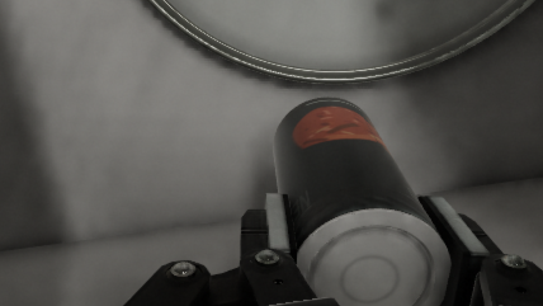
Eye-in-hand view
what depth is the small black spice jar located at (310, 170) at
6.4 in
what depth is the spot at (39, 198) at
11.9 in
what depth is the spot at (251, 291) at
4.4 in
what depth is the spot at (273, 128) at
11.6 in
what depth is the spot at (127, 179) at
11.8 in
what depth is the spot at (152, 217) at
12.1 in
